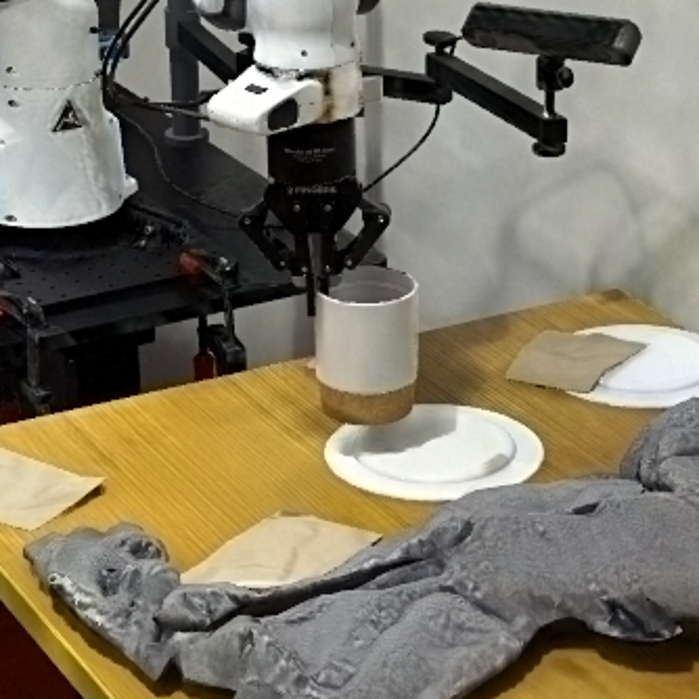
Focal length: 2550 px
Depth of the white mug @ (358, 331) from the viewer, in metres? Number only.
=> 2.13
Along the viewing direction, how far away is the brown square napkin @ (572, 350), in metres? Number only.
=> 2.38
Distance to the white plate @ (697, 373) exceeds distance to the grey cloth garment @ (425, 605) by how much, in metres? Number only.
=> 0.46
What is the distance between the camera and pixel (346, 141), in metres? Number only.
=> 2.09
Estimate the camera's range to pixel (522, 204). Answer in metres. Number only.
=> 2.77
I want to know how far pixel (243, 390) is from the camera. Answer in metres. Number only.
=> 2.34
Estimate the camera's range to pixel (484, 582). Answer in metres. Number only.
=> 1.92
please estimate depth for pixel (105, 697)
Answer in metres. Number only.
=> 1.86
